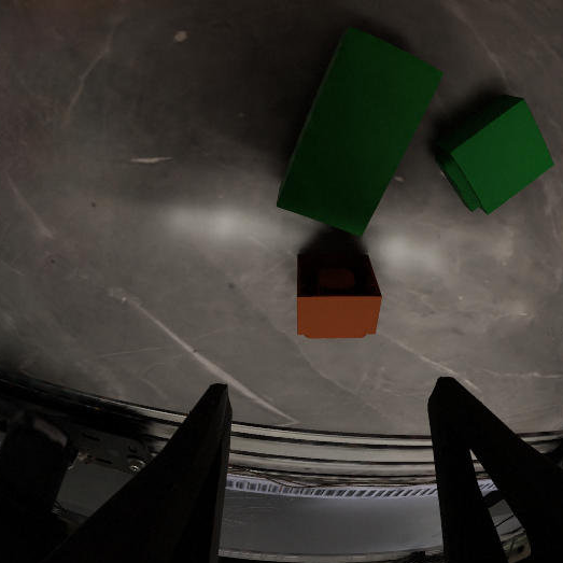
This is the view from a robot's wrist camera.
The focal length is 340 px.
Query: Check: the long green toy brick near (374,85) lies to the left of the end effector?
(A) Yes (B) No
Result: B
Query: how far sideways is the orange-brown toy brick near (347,291) from the tool tip
Result: right 0.8cm
Query: Am I, at my fingertips, closer than 20cm to the spot at (259,363)?
(A) Yes (B) No
Result: A
Query: How far left or right of the fingertips is the spot at (240,408)?
(A) left 4.9cm (B) right 4.9cm
Result: A
Query: tcp to the orange-brown toy brick near (347,291) along the approach axis, how far
(A) 8.7cm (B) 4.7cm
Result: B
